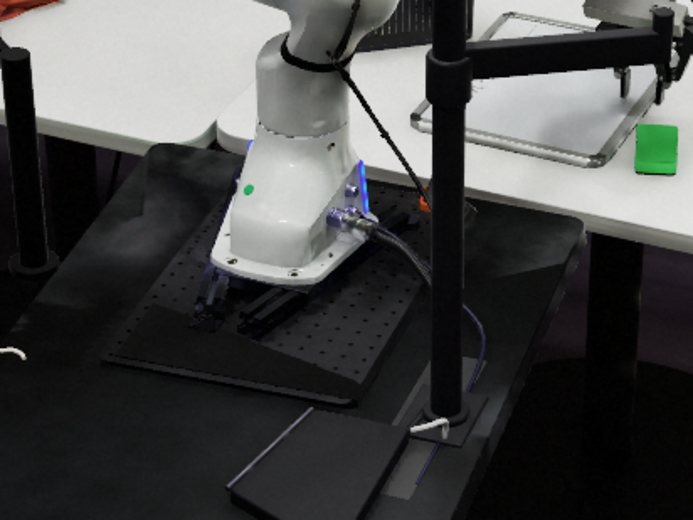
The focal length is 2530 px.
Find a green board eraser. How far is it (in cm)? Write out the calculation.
Location: (648, 145)
Edge pixels: (635, 150), (677, 150)
Span in the image = 677 − 635 = 42 px
Real span ≈ 5.6 cm
Depth = focal length × real span / span in the image = 2530 × 5.6 / 42 = 337.3 cm
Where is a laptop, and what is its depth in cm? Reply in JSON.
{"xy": [330, 500], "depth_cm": 265.2}
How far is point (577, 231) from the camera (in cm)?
314.4
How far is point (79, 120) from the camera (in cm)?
346.1
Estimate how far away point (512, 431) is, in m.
4.072
